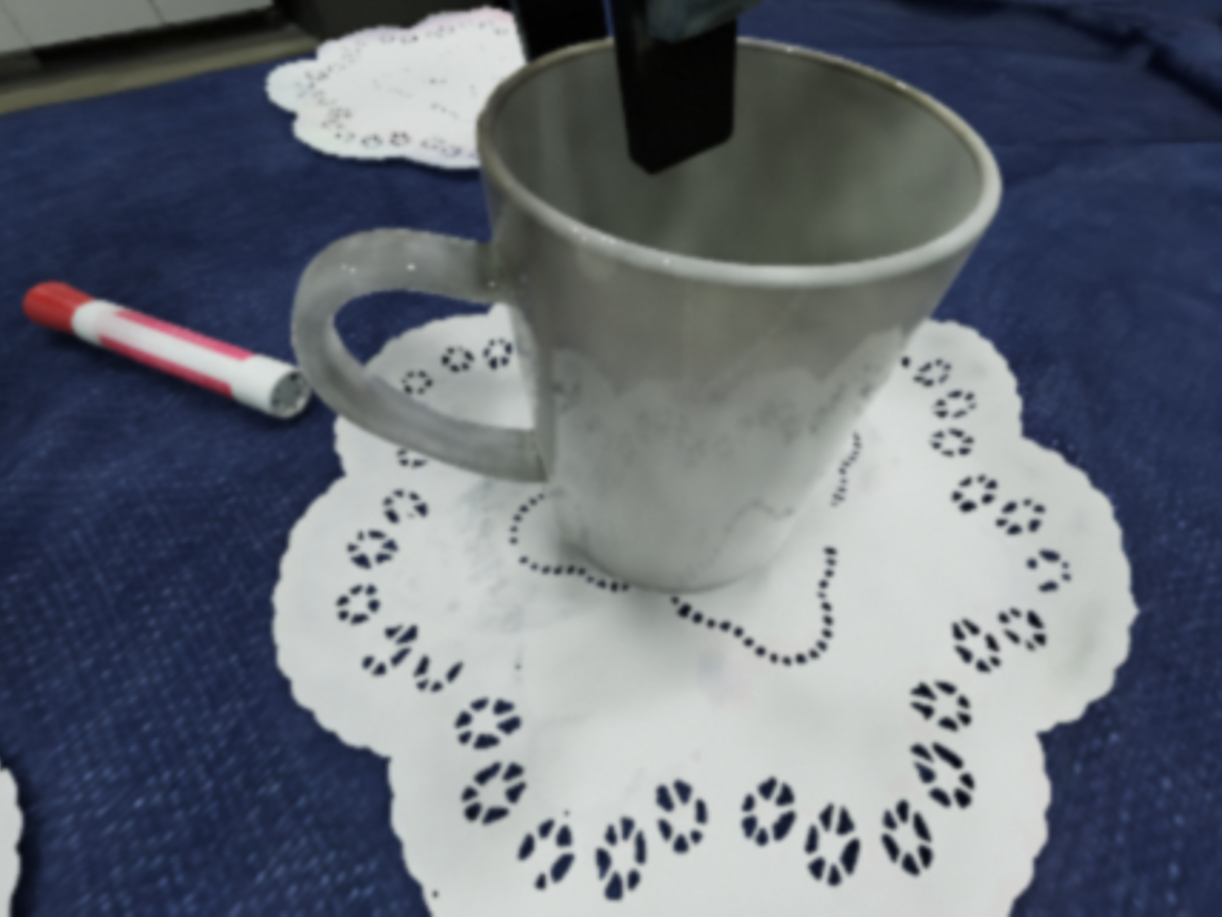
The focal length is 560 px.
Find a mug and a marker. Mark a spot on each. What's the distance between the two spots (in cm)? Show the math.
Mug: pixel (646, 324), depth ~ 8.0 cm
Marker: pixel (144, 332), depth ~ 20.0 cm
Offset across the image ~ 18.1 cm
Depth offset = 20.0 - 8.0 = 12.0 cm
Straight-line distance = sqrt(offset across the image**2 + depth offset**2) = sqrt(18.1**2 + 12.0**2) = 21.7 cm
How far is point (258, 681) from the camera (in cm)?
14.7
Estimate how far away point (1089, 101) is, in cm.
43.7
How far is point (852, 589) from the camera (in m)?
0.169
